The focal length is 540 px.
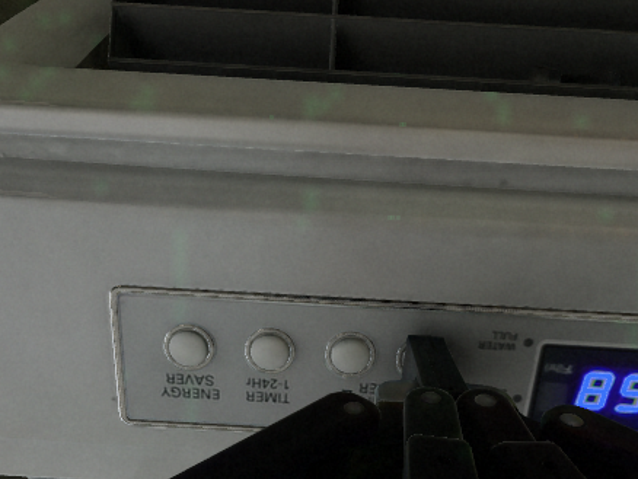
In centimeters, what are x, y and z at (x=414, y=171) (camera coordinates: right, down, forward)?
(3.0, -2.1, 17.2)

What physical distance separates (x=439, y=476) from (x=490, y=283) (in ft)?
0.282

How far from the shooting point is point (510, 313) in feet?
0.535

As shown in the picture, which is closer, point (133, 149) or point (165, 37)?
point (133, 149)

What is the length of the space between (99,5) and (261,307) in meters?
0.156

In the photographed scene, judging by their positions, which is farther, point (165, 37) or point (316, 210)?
point (165, 37)

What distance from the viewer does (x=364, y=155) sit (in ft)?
0.564

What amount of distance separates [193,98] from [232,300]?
0.204ft

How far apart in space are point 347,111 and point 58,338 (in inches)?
4.50

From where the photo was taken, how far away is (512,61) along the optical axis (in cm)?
21.7

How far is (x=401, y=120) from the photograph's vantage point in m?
0.164

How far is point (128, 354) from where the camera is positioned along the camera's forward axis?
170mm

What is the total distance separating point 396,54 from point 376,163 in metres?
0.067

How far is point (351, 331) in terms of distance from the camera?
6.54 inches

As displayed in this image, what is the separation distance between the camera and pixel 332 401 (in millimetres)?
117

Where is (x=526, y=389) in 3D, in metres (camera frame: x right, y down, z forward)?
(0.067, 0.049, 0.169)

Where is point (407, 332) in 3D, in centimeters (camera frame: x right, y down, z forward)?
(2.7, 2.9, 16.6)

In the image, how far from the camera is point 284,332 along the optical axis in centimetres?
16.7

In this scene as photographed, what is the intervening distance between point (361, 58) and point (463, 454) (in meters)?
0.168

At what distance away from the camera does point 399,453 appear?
0.374 ft

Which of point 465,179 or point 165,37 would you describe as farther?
point 165,37
